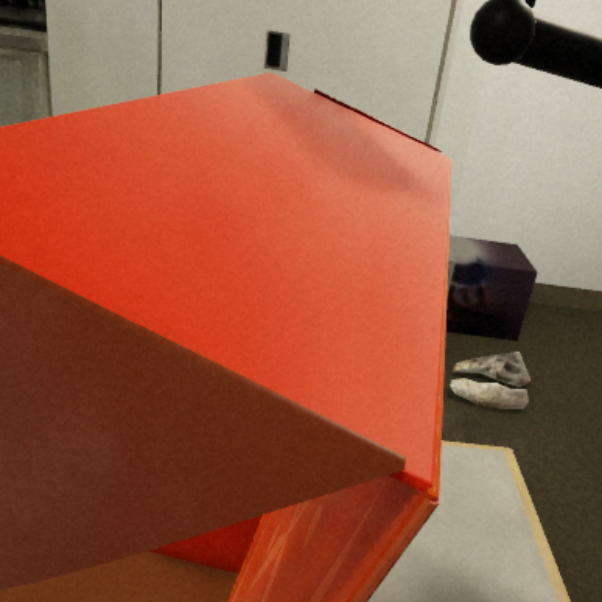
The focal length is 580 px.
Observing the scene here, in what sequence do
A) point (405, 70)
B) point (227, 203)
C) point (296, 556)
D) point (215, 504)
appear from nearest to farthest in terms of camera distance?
point (215, 504) < point (227, 203) < point (296, 556) < point (405, 70)

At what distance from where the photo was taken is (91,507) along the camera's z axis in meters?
0.064

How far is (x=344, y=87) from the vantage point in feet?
5.468

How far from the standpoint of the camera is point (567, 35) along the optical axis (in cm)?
30.3

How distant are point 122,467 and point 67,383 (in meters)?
0.012

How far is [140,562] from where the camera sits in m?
0.393

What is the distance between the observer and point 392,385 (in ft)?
0.283

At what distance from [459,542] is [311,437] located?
0.411 metres

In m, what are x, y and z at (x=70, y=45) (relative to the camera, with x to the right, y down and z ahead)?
(-0.649, -0.729, 1.687)

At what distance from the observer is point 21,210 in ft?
0.292

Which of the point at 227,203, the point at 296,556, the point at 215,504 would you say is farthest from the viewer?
the point at 296,556

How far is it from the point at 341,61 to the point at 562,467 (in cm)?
133.4

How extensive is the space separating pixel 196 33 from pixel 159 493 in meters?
1.777

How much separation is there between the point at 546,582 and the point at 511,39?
359 mm

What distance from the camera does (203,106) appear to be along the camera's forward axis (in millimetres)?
170

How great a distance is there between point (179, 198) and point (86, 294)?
4.0cm

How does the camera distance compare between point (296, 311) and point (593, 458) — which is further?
point (593, 458)

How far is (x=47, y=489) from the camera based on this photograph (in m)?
0.064

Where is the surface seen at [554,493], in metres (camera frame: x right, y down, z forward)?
(0.692, 0.523, 1.552)

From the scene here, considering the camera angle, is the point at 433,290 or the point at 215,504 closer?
the point at 215,504

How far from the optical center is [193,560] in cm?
39.5

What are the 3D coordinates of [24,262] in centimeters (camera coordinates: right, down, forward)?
(-3.6, -0.5, 7.9)

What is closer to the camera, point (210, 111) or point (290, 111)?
point (210, 111)
